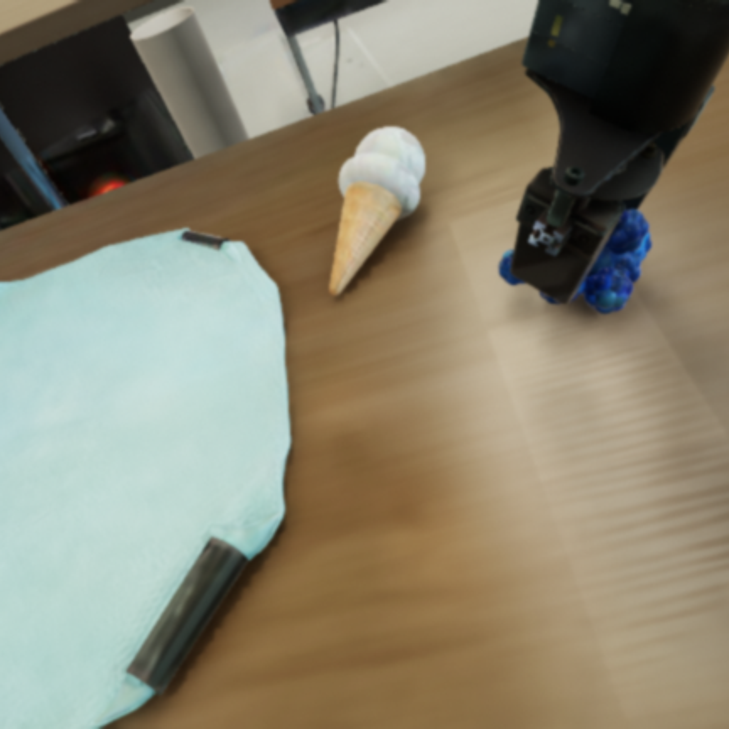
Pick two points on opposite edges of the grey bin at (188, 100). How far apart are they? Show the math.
Actual size ≈ 14.3 cm
Edges: (162, 98), (220, 69)
Size in pixels = sqrt((220 - 162)^2 + (98 - 69)^2) = 65 px
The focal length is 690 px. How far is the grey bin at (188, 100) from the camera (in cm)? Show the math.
Depth = focal length * actual size / size in pixels = 690 * 14.3 / 65 = 151.8 cm
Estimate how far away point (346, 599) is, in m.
0.225
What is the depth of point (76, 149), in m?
1.733
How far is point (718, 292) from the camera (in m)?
0.264
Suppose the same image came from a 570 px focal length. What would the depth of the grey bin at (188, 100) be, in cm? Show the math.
Depth = focal length * actual size / size in pixels = 570 * 14.3 / 65 = 125.4 cm
